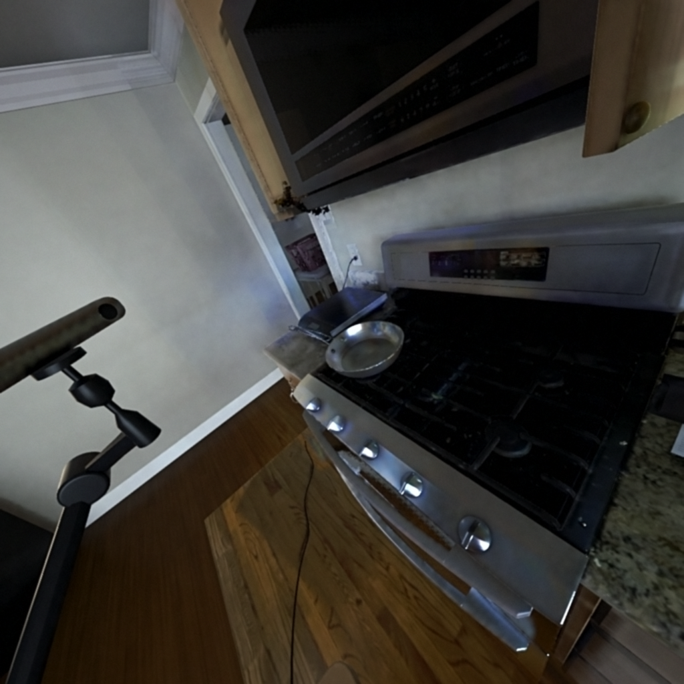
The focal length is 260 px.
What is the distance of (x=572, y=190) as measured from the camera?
615 millimetres

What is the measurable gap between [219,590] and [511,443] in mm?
1639

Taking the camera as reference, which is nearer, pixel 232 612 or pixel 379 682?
pixel 379 682

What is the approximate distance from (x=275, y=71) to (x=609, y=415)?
95.9 centimetres

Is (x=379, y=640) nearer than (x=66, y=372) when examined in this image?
No

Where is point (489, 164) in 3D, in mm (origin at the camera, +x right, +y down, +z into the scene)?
(404, -486, 706)

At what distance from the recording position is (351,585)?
45.01 inches

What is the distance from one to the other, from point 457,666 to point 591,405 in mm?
1034

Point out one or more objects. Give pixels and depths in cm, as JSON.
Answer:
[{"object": "gas stove", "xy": [580, 432], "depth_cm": 46.5}, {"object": "stove knob", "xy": [415, 483], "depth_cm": 49.8}, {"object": "steel frying pan", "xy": [381, 345], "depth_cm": 88.4}]

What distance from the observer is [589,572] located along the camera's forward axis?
34.6 centimetres

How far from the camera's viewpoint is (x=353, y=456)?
0.798 m

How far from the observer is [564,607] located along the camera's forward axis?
331mm

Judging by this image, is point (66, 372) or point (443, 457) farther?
point (443, 457)

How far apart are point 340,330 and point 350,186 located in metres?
0.550

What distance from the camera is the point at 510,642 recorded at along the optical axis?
54.4cm

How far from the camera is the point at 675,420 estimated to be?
0.874 ft

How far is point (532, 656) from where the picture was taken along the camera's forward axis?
23.37 inches

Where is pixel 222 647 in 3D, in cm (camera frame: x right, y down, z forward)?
(-52.6, 134.0, 112.8)
